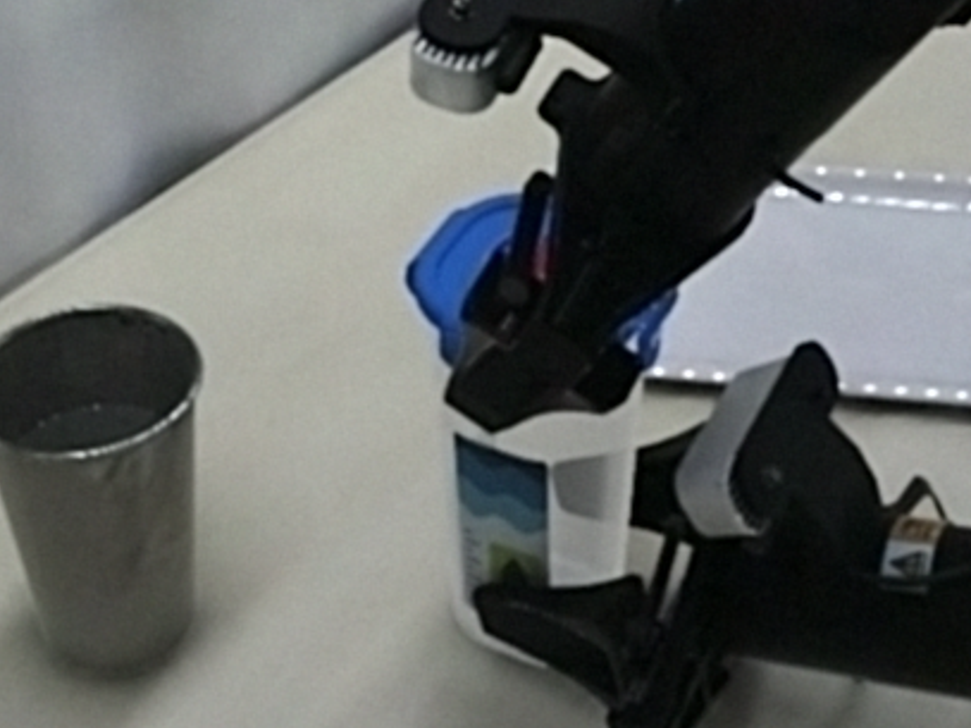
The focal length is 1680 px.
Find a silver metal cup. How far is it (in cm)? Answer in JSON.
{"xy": [82, 457], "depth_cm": 57.7}
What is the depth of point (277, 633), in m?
0.669
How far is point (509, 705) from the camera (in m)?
0.635
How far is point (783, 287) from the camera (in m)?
0.847
